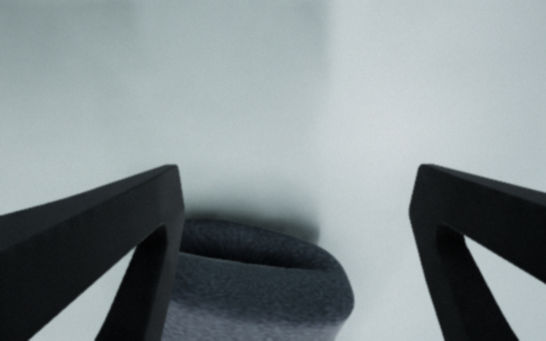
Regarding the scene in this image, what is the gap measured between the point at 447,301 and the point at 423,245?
0.013 meters

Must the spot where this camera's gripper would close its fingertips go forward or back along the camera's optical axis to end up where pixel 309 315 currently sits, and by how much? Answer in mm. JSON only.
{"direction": "forward", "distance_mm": 33}

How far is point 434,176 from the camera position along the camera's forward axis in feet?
0.248

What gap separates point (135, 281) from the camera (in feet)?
0.229

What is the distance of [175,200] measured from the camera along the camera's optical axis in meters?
0.081

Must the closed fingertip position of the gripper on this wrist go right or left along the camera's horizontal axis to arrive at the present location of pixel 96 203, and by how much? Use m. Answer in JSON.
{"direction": "left", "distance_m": 0.029}

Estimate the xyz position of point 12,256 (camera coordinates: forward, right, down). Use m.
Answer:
(0.033, -0.023, 0.008)

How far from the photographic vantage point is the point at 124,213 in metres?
0.055

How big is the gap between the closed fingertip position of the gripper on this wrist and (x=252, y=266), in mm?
57

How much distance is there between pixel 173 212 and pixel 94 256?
0.033 metres

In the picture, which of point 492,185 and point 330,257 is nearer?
point 492,185

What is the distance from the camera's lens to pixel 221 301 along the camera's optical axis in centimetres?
11.9

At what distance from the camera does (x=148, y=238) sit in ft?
0.246

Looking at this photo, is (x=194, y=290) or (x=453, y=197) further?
(x=194, y=290)

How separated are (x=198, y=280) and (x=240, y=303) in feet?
0.052

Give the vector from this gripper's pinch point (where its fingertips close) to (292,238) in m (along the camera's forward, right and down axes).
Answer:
(0.059, 0.002, 0.022)

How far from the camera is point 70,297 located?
0.042 metres

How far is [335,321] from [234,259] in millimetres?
44

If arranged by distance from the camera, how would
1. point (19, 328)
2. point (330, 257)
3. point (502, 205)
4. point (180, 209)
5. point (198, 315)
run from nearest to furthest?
point (19, 328) < point (502, 205) < point (180, 209) < point (198, 315) < point (330, 257)

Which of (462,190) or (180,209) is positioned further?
(180,209)

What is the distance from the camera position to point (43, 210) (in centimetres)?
4.5

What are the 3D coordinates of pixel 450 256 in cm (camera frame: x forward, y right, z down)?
(7.3, 3.5, 1.7)

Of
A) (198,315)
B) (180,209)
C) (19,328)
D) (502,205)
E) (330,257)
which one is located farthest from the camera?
(330,257)

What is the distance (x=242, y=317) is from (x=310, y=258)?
0.118ft

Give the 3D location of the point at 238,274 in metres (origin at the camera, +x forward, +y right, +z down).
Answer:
(0.128, -0.012, 0.036)

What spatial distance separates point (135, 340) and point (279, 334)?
0.225ft

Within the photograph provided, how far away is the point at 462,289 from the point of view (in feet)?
0.227
